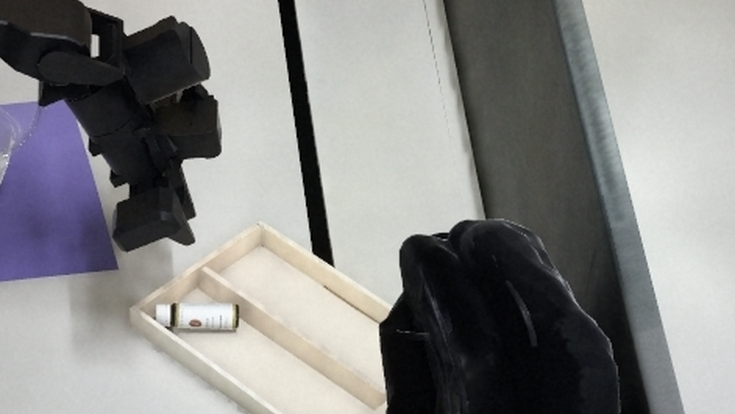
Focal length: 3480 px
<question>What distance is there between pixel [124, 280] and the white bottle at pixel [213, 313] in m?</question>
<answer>about 0.11 meters</answer>
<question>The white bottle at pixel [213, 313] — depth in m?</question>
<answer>about 3.27 meters</answer>
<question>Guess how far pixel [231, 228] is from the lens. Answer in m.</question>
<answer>about 3.40 meters</answer>
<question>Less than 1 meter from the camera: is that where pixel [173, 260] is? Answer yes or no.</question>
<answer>no</answer>
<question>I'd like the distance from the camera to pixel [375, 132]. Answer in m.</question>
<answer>about 3.52 meters</answer>
